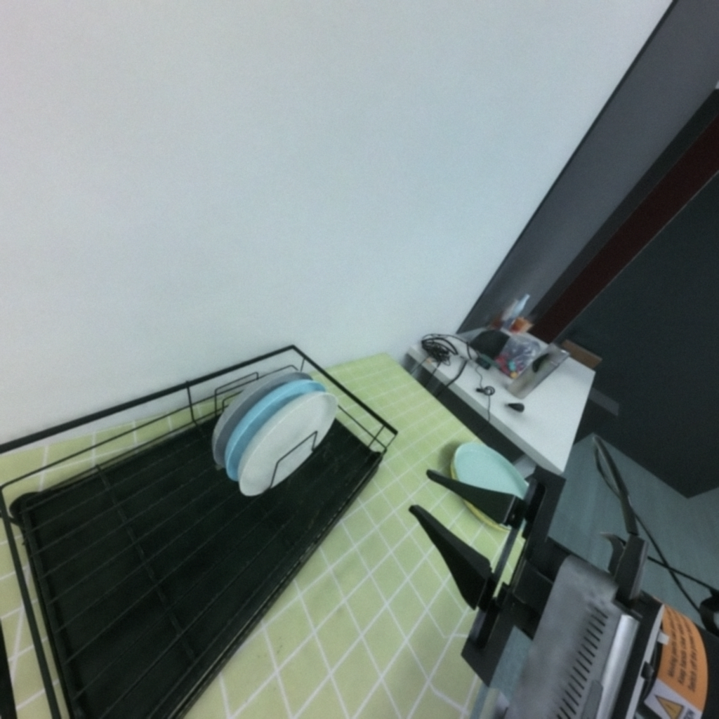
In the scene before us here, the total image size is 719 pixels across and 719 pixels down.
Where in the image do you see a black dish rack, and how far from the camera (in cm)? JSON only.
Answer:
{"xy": [48, 693], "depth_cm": 17.3}

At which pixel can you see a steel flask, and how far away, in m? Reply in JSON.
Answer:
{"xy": [531, 376], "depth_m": 0.827}

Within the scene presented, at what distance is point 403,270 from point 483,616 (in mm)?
616

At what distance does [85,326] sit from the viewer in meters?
0.290

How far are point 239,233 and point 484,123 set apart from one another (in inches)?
21.59

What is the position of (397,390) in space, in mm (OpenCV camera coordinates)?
(116, 93, 698)

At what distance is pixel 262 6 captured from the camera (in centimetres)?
22.4

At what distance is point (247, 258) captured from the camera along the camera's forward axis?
357 mm

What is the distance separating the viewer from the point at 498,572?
6.84 inches

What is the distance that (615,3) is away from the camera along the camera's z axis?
492mm

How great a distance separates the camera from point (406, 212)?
1.628 ft

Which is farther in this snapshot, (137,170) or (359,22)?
(359,22)

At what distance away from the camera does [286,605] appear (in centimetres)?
29.4

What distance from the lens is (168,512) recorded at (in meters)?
0.321

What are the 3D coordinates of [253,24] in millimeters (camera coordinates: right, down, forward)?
(-105, -330, 227)

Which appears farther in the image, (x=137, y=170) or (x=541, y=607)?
(x=137, y=170)

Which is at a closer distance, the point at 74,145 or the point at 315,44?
the point at 74,145

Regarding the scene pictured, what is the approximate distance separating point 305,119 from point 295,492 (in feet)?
1.777

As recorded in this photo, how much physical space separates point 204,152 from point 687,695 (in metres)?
0.535
